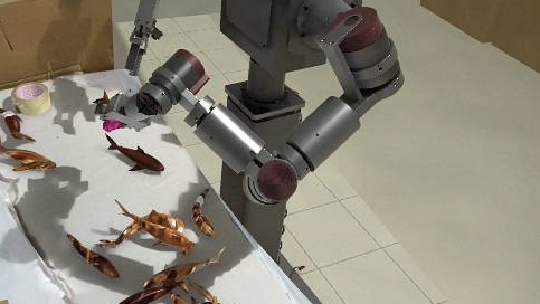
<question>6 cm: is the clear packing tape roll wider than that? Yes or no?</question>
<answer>Yes.</answer>
